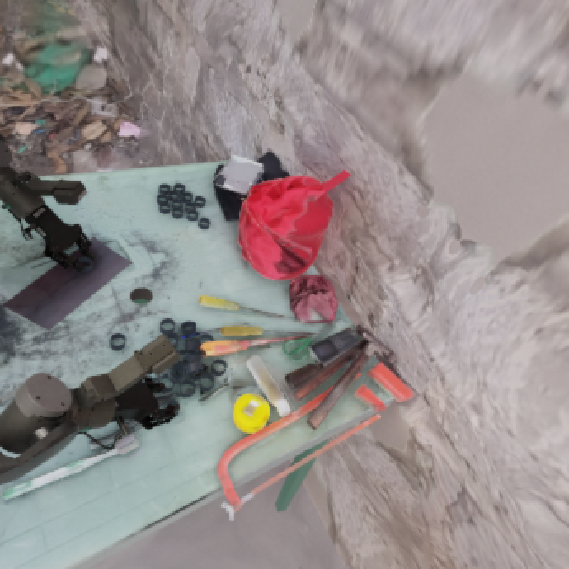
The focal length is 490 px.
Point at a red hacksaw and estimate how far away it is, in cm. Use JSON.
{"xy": [239, 447], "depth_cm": 86.1}
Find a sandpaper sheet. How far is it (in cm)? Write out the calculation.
Position in the image: (65, 292)
Opposite edges: (25, 318), (114, 250)
Apparent size = √((114 − 25)² + (318 − 250)²) = 112 px
Real size ≈ 22.7 cm
Depth = focal length × real size ÷ apparent size = 490 × 22.7 ÷ 112 = 99.3 cm
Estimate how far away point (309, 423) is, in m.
0.91
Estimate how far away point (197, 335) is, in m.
1.01
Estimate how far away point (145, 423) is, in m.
0.77
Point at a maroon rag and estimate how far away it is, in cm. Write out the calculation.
Position in the image: (309, 305)
Opposite edges: (289, 299), (338, 299)
Apparent size = 338 − 289 = 49 px
Real size ≈ 11.8 cm
Depth = focal length × real size ÷ apparent size = 490 × 11.8 ÷ 49 = 118.0 cm
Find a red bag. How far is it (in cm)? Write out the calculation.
Position in the image: (292, 213)
Opposite edges: (247, 199), (324, 231)
Apparent size = √((324 − 247)² + (231 − 199)²) = 83 px
Real size ≈ 18.3 cm
Depth = focal length × real size ÷ apparent size = 490 × 18.3 ÷ 83 = 108.0 cm
